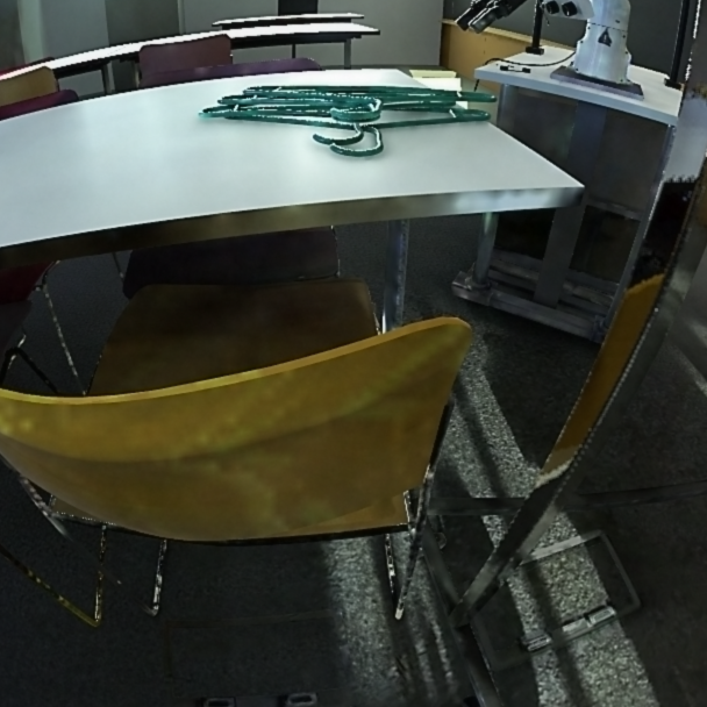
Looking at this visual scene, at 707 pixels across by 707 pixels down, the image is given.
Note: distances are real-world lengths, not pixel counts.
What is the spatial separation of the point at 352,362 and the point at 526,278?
4.534 ft

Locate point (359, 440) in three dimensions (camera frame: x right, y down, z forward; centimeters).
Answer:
(0.4, 6.2, 32.6)

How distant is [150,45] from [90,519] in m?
2.130

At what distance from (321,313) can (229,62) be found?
1925 millimetres

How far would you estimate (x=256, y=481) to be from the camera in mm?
318

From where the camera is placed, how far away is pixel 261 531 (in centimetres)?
40.4

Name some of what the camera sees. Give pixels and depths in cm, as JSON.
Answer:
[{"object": "yellow chair", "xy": [321, 451], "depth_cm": 31.6}]

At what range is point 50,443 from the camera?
0.227m

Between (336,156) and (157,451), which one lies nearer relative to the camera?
(157,451)

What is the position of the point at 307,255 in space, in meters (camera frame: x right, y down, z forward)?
(-0.090, -0.190, 0.878)

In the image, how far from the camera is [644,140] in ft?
3.365

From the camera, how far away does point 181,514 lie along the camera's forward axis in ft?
1.101

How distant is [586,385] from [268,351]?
51.2 cm

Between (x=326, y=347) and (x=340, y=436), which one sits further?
(x=326, y=347)

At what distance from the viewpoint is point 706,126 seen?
0.426ft

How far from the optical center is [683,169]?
0.150 metres

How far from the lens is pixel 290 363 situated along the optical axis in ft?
0.721

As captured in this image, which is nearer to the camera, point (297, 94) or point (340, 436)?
point (340, 436)
